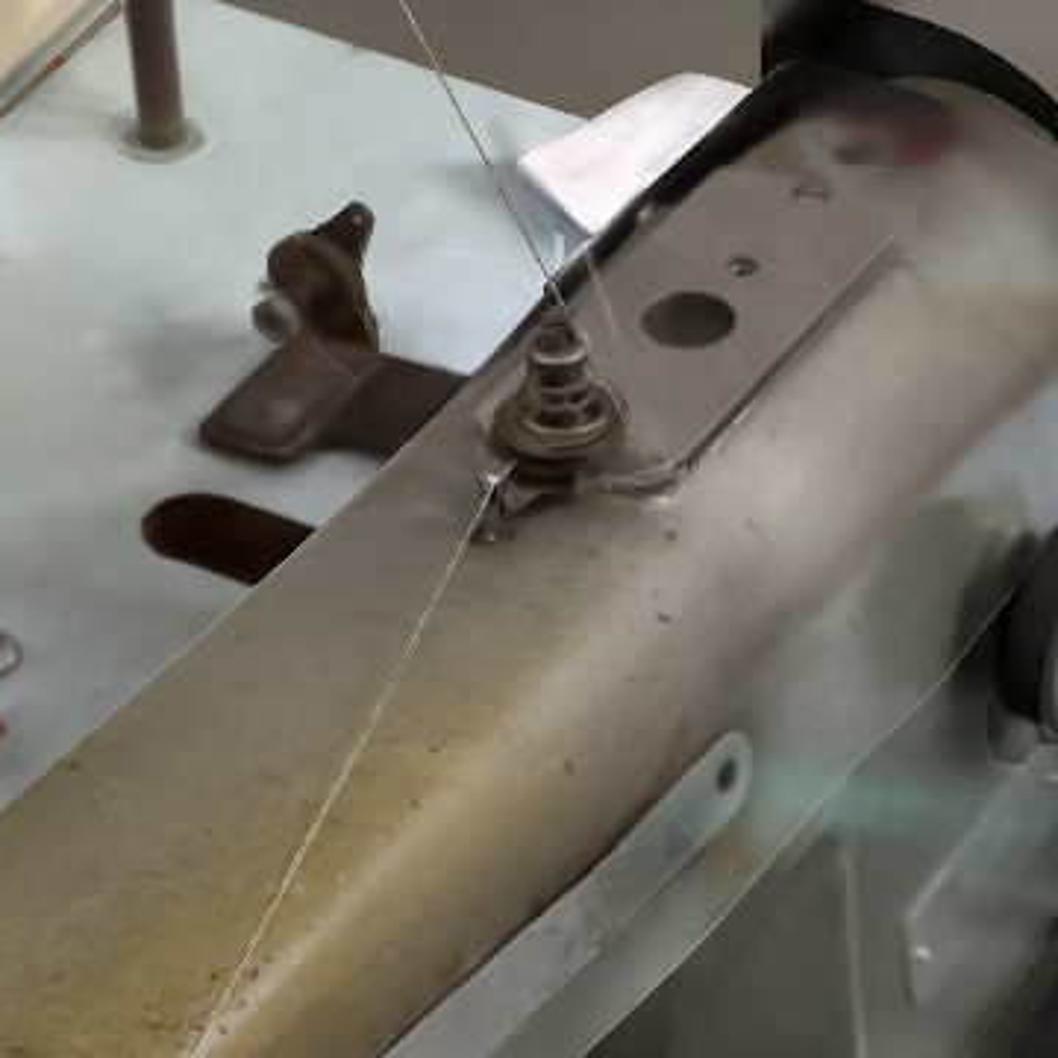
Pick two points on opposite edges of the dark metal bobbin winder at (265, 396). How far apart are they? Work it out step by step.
Physical size: about 5.5 cm
Opposite edges: (191, 447), (378, 320)
Apparent size = sqrt((378 - 191)^2 + (447 - 320)^2) = 226 px
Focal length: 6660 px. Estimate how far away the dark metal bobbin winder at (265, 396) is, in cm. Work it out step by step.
Distance from the camera = focal length * physical size / apparent size = 6660 * 5.5 / 226 = 162.1 cm
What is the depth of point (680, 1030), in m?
1.31
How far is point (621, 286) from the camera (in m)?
1.27
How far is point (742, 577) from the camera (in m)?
1.22
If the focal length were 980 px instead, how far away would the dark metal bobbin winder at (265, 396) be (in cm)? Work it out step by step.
Distance from the camera = focal length * physical size / apparent size = 980 * 5.5 / 226 = 23.8 cm
